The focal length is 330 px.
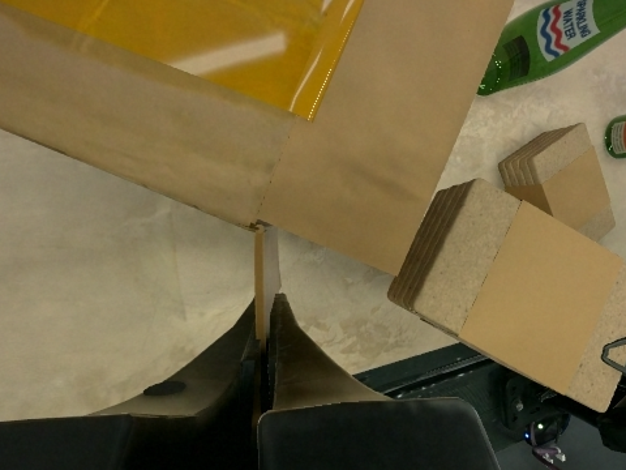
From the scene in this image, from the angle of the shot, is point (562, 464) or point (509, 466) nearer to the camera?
point (509, 466)

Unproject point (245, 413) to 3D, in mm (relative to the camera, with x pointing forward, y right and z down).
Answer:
(72, -15, 39)

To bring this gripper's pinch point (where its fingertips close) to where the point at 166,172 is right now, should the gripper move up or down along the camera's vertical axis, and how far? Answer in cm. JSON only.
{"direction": "up", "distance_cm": 3.8}

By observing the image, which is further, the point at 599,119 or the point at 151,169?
the point at 599,119

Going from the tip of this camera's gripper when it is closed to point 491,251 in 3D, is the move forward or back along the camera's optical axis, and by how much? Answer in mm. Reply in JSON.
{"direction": "forward", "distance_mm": 70}

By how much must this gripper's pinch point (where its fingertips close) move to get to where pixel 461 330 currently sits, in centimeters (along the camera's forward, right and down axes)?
(6.5, 10.7, 3.6)

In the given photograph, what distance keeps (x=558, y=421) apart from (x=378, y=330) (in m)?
0.352

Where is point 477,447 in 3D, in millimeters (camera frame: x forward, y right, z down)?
(27, 13, 17)

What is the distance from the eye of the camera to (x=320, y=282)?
35.1 cm

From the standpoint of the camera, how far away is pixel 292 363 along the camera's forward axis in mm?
76

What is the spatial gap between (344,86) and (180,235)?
25.0cm

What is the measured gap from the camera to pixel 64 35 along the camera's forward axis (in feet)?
0.265

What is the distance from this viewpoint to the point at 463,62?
0.359 feet

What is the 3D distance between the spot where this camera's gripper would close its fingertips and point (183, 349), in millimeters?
219

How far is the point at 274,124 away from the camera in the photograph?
0.086m

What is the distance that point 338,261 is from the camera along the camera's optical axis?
35.7 cm

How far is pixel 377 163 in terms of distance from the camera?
0.333ft

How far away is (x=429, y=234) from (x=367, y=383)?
9.77 inches

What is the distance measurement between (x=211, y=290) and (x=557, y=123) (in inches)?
19.33

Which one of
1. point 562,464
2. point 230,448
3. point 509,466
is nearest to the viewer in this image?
point 230,448

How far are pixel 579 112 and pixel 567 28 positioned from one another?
23.1cm

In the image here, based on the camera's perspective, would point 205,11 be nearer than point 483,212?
Yes

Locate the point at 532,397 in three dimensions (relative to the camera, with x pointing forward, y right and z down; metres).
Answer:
(0.434, 0.283, 0.210)

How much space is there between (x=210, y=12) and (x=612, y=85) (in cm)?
62.4

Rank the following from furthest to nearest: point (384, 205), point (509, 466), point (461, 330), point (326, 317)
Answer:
point (509, 466) → point (326, 317) → point (461, 330) → point (384, 205)

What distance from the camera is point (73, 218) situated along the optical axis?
10.63 inches

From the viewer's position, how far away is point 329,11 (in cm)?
8.6
